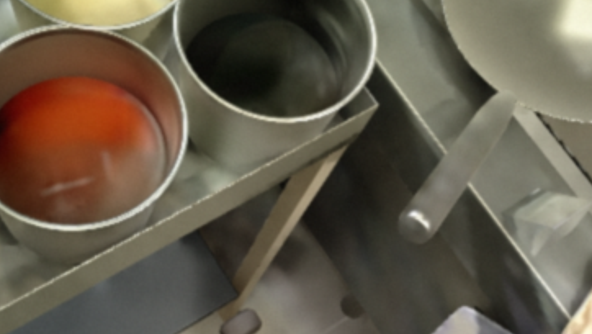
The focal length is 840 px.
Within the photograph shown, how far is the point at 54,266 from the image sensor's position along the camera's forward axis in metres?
0.675

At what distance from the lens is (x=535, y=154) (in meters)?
0.758

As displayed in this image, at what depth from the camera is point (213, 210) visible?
2.318ft

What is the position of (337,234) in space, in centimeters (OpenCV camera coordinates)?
(5.3, 8.7, 107.4)

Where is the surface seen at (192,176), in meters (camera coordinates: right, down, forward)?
(-0.092, 0.008, 0.736)

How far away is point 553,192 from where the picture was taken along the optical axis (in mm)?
729

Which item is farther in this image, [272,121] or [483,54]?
[483,54]

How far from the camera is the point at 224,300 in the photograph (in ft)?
3.965

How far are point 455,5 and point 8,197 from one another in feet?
1.417

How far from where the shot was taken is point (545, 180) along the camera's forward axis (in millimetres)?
749

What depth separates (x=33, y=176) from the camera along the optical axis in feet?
2.046

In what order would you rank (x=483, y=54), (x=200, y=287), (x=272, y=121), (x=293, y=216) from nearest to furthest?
(x=272, y=121) < (x=483, y=54) < (x=293, y=216) < (x=200, y=287)

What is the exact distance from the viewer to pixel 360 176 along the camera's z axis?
95.3cm

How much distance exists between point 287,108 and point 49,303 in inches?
9.98

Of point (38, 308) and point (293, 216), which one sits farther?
point (293, 216)

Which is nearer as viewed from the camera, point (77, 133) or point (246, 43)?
point (77, 133)

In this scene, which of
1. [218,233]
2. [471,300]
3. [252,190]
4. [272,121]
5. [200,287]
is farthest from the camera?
[218,233]

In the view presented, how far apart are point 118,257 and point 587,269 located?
39.3 cm

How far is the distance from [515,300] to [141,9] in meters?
0.421

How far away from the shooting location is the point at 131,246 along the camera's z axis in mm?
652

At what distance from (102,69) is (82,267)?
6.18 inches

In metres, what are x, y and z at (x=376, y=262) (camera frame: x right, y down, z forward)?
(0.098, 0.116, 1.018)

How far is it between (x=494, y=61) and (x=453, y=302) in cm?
27.4
